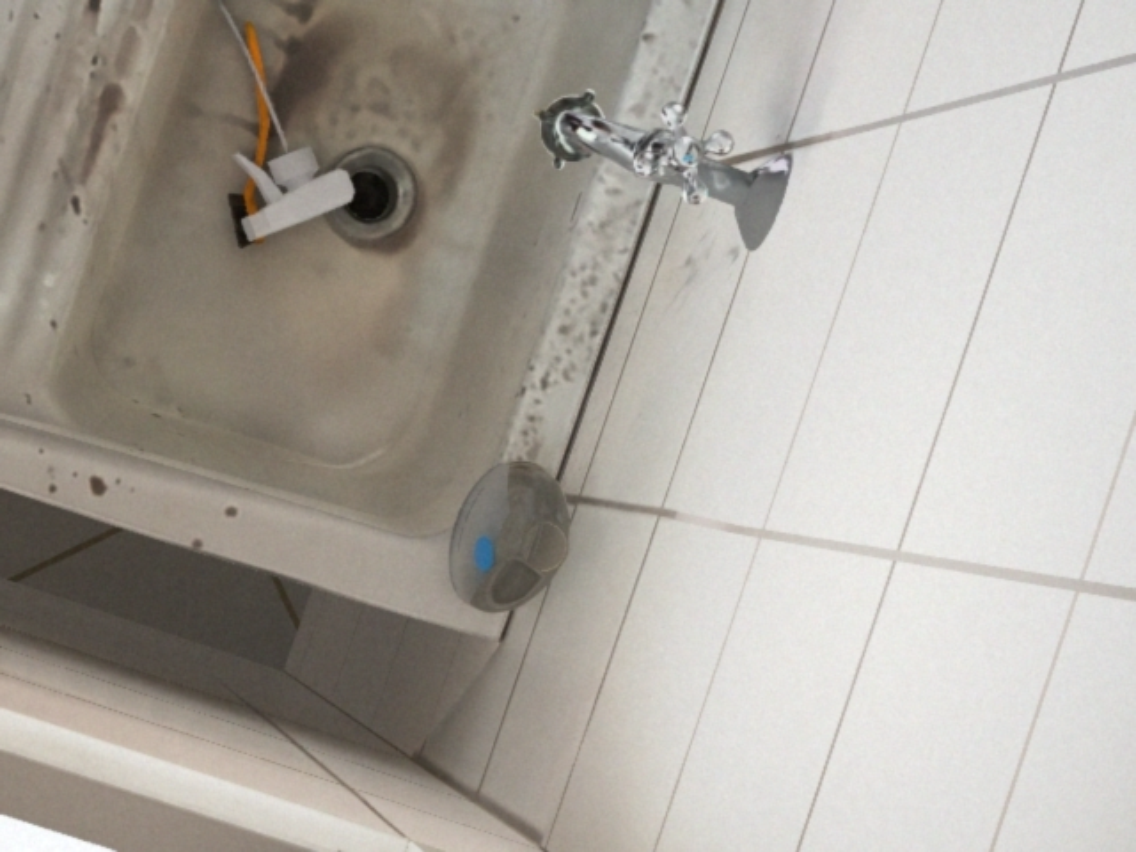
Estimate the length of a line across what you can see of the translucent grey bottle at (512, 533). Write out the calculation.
True size ≈ 9.5 cm
Endpoints: (475, 608), (545, 468)
Size in pixels = √((545 − 475)² + (608 − 468)²) = 157 px
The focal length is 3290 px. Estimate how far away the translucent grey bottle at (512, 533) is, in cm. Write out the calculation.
Depth = focal length × true size / size in pixels = 3290 × 9.5 / 157 = 199.1 cm
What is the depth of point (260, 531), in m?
1.961
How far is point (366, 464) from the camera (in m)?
2.230
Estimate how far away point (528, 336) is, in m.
2.019
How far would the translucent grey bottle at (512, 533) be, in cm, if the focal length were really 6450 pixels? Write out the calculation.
Depth = focal length × true size / size in pixels = 6450 × 9.5 / 157 = 390.3 cm
